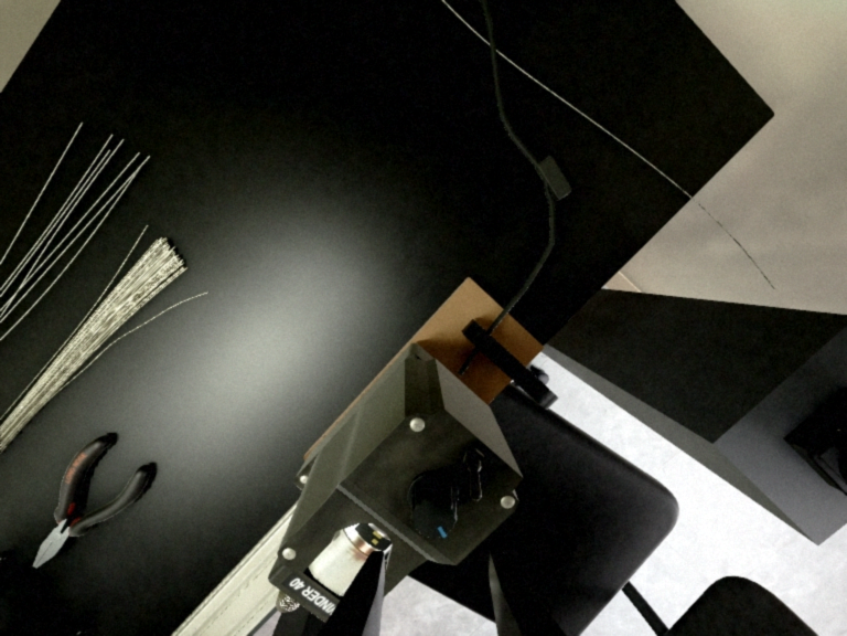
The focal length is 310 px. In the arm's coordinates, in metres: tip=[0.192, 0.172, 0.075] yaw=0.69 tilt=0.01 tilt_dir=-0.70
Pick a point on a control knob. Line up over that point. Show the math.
Control knob: at (433, 493)
Going straight down, the gripper lands at: (434, 520)
Error right in the image: about 0.000 m
Error up in the image: about 0.011 m
Image right, in the arm's axes = (cos(yaw), sin(yaw)) = (cos(0.69), sin(0.69)) = (0.771, 0.637)
Image up, in the arm's axes = (-sin(yaw), cos(yaw)) = (-0.637, 0.771)
Move = error right * image right + error up * image up = 0.000 * (0.771, 0.637) + 0.011 * (-0.637, 0.771) = (-0.007, 0.008) m
Target = tip + move = (0.192, 0.172) + (-0.007, 0.008) = (0.185, 0.180) m
Distance to move = sqrt((-0.007)^2 + 0.008^2) = 0.011 m
Lined up to begin with (within 0.02 m)? 0.011 < 0.02, so yes
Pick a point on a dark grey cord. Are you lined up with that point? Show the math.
Dark grey cord: at (529, 157)
Going straight down, the gripper lands at: (434, 520)
Error right in the image: about 0.068 m
Error up in the image: about 0.169 m
Image right, in the arm's axes = (cos(yaw), sin(yaw)) = (cos(0.69), sin(0.69)) = (0.771, 0.637)
Image up, in the arm's axes = (-sin(yaw), cos(yaw)) = (-0.637, 0.771)
Move = error right * image right + error up * image up = 0.068 * (0.771, 0.637) + 0.169 * (-0.637, 0.771) = (-0.055, 0.174) m
Target = tip + move = (0.192, 0.172) + (-0.055, 0.174) = (0.137, 0.346) m
Distance to move = sqrt((-0.055)^2 + 0.174^2) = 0.182 m
Lined up (within 0.02 m)? 0.182 >= 0.02, so no
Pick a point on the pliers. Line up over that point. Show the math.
Pliers: at (90, 449)
Going straight down, the gripper lands at: (434, 520)
Error right in the image: about -0.255 m
Error up in the image: about -0.039 m (measured parallel to the ground, though from here the point appears above the landing spot)
Image right, in the arm's axes = (cos(yaw), sin(yaw)) = (cos(0.69), sin(0.69)) = (0.771, 0.637)
Image up, in the arm's axes = (-sin(yaw), cos(yaw)) = (-0.637, 0.771)
Move = error right * image right + error up * image up = -0.255 * (0.771, 0.637) + (-0.039) * (-0.637, 0.771) = (-0.172, -0.193) m
Target = tip + move = (0.192, 0.172) + (-0.172, -0.193) = (0.020, -0.021) m
Distance to move = sqrt((-0.172)^2 + (-0.193)^2) = 0.259 m
Lined up to begin with (within 0.02 m)? 0.259 >= 0.02, so no
